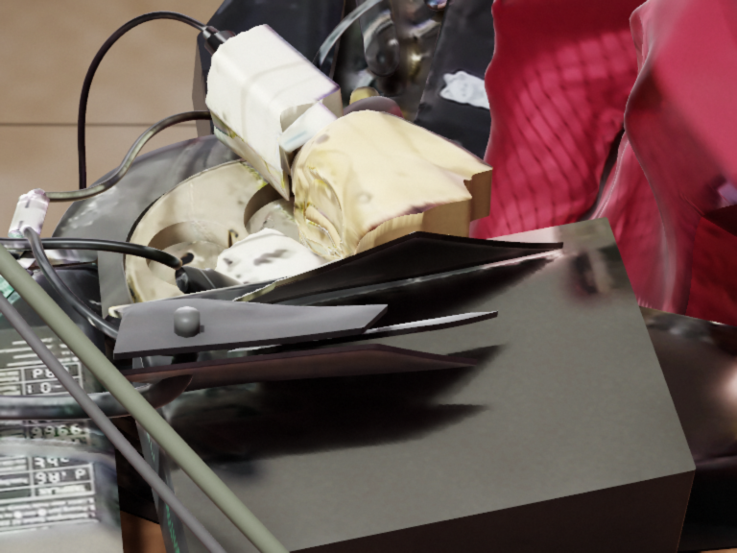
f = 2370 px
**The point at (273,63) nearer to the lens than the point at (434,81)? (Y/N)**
Y.

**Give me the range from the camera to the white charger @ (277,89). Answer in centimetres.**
95.4

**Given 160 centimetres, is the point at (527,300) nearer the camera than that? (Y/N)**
Y.

